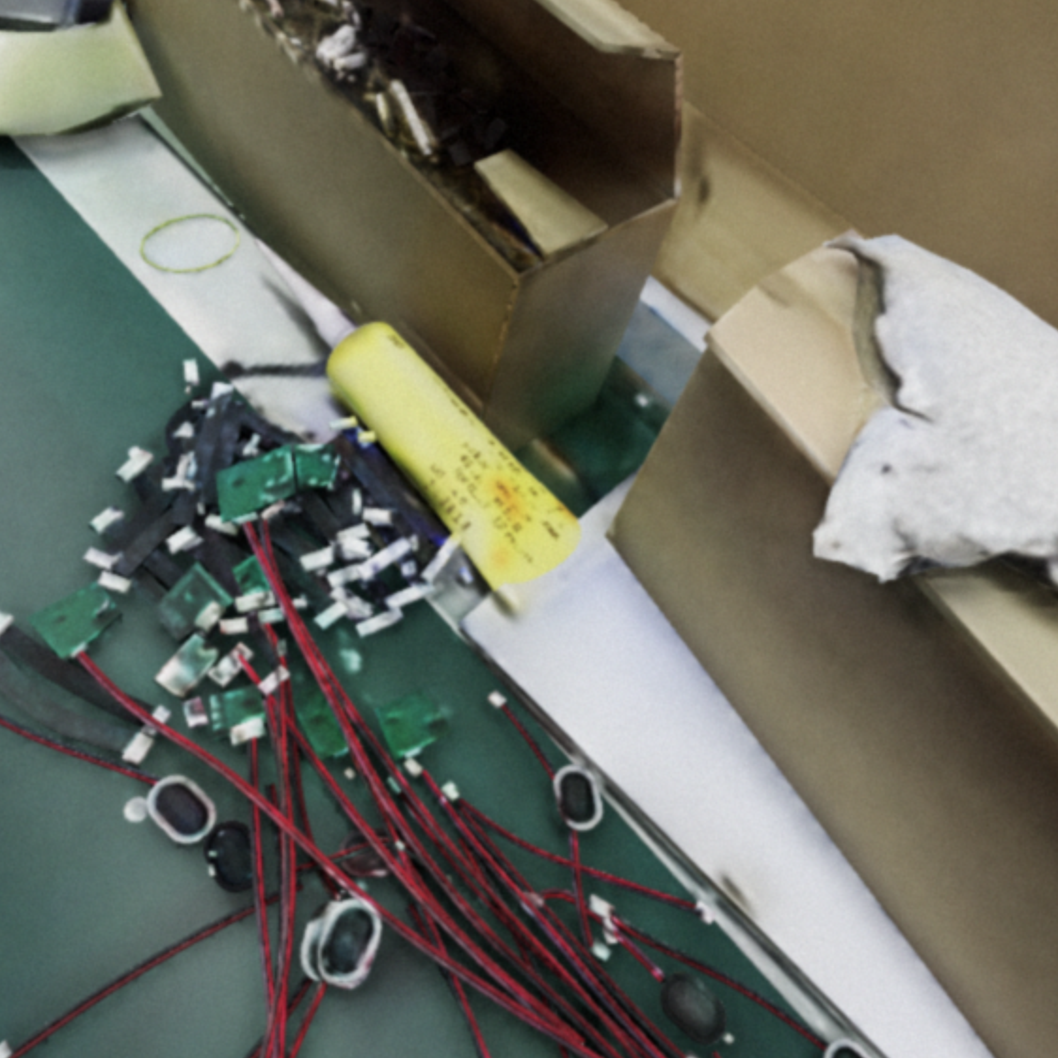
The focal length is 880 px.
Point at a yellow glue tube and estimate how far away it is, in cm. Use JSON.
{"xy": [511, 503], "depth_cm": 27.5}
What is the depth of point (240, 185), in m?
0.366
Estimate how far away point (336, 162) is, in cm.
29.5
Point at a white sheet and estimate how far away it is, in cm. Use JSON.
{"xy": [782, 861], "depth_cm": 23.6}
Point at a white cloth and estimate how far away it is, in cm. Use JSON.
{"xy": [934, 454], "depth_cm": 16.4}
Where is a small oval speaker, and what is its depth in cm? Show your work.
Position in the image: (343, 940)
Opposite edges: (324, 932), (376, 950)
Apparent size = √((376 - 324)² + (950 - 932)²) = 55 px
Physical size ≈ 1.3 cm
Depth = focal length × physical size / apparent size = 880 × 1.3 / 55 = 20.8 cm
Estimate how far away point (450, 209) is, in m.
0.257
